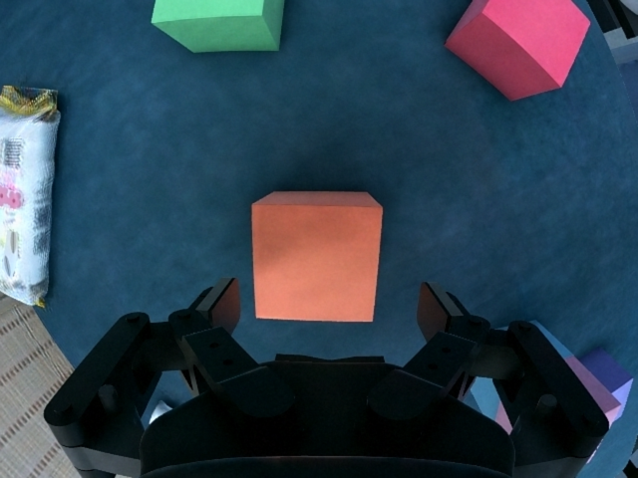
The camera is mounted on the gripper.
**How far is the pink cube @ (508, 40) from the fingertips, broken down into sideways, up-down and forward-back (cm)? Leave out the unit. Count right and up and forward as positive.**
[11.0, 14.5, 3.6]

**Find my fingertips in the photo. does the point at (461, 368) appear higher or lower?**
Lower

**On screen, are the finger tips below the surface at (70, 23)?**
Yep

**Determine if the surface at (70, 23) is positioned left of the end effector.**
Yep

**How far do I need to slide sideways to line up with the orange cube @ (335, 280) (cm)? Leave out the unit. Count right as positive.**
0.3

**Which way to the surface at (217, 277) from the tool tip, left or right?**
left

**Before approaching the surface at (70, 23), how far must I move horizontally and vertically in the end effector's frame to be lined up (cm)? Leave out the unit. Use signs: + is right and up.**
[-25.3, 22.0]

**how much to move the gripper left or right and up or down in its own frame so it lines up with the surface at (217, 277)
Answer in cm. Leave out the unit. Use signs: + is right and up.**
[-9.2, -3.2]

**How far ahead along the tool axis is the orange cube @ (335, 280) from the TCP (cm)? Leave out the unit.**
3.0

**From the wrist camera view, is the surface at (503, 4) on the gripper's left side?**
Nope

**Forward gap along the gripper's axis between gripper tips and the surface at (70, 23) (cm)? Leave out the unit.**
9.9

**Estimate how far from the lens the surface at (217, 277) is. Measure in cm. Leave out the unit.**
26.0

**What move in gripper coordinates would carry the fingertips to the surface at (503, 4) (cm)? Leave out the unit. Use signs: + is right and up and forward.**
[10.7, 16.8, 3.1]

